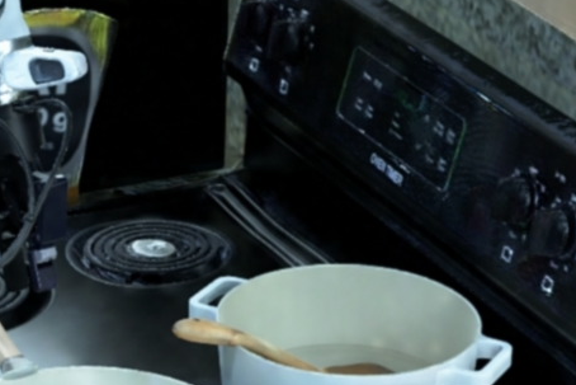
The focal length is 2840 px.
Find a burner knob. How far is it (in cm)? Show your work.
Position in the image: (505, 201)
Opposite edges: (506, 222), (517, 176)
Span in the image = sqrt((517 - 506)**2 + (222 - 176)**2) = 47 px
Real span ~ 4.4 cm
Depth = focal length * real span / span in the image = 2840 * 4.4 / 47 = 265.9 cm
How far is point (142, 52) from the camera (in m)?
3.285
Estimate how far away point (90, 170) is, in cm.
331.4
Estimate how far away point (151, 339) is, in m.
2.863
